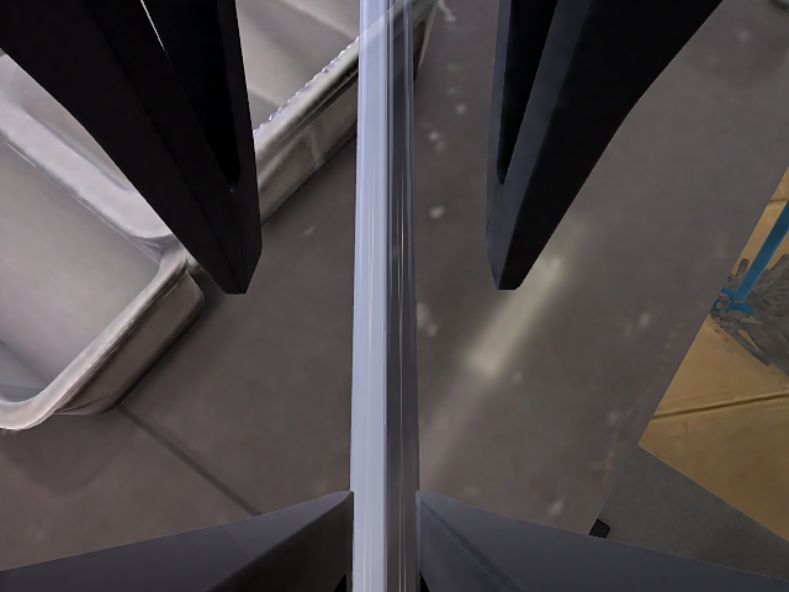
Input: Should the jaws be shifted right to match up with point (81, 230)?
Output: no
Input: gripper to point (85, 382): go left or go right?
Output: left
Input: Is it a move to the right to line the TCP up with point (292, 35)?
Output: no
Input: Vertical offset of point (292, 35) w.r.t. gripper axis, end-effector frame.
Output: up 146 millimetres
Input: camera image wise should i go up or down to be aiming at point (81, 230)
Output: up
